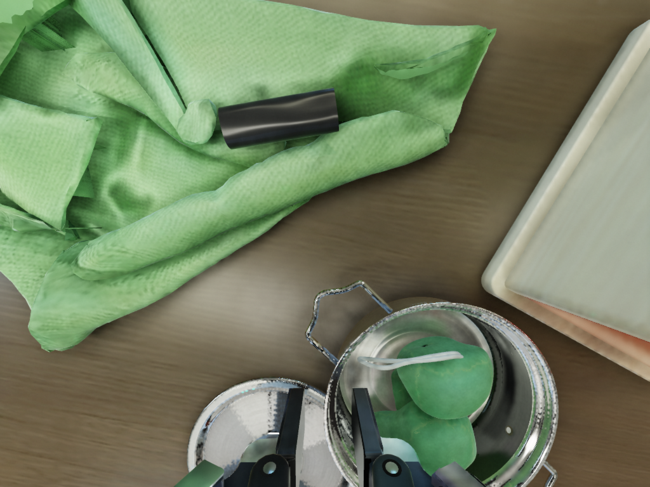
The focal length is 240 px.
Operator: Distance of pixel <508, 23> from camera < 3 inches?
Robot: no
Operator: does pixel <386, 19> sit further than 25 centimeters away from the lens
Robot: no
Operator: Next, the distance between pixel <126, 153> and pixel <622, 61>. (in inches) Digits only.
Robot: 9.6
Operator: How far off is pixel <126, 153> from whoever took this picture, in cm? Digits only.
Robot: 12.3
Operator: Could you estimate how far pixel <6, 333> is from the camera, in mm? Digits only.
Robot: 135
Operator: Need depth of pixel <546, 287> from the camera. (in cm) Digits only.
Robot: 9.9
